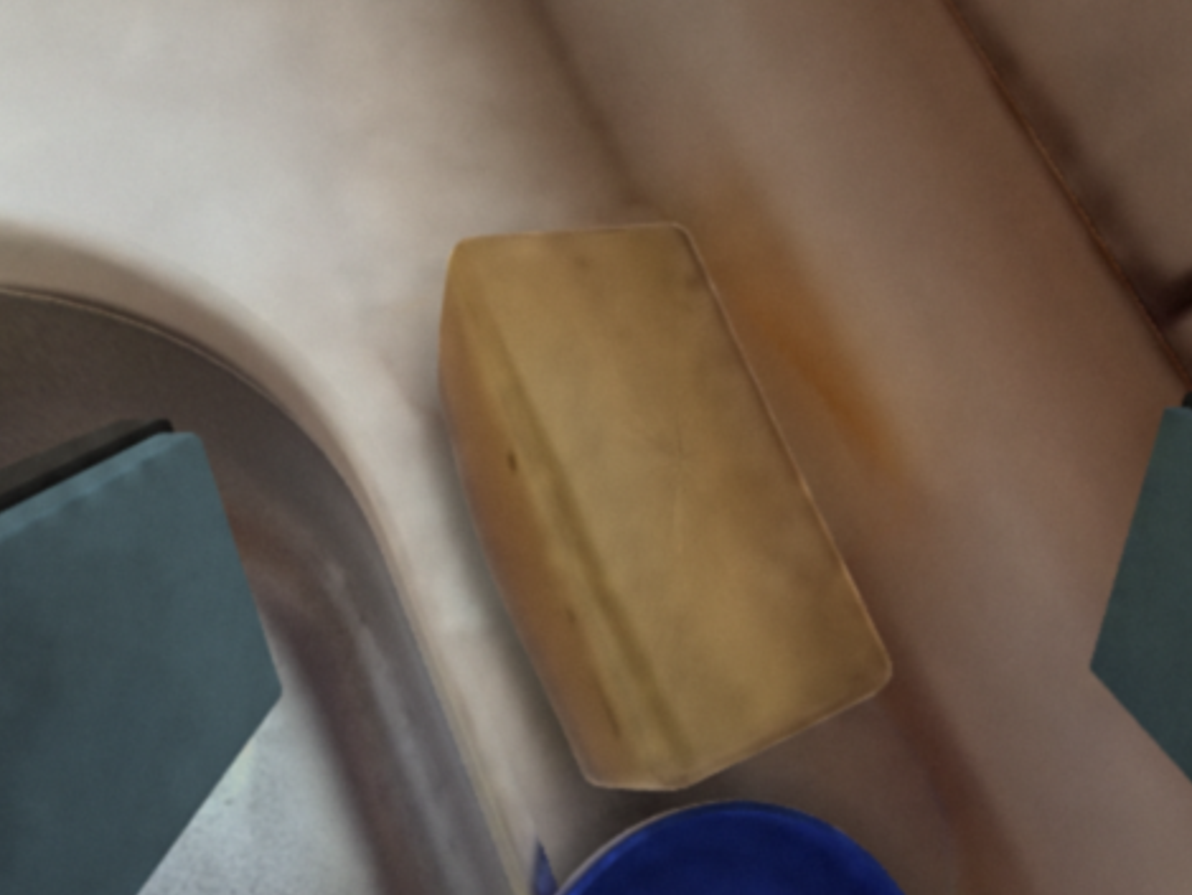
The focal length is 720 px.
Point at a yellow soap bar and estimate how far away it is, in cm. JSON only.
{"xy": [636, 395], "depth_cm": 11.7}
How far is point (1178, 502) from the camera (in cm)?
6.2
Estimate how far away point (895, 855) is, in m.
0.155
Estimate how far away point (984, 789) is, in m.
0.149
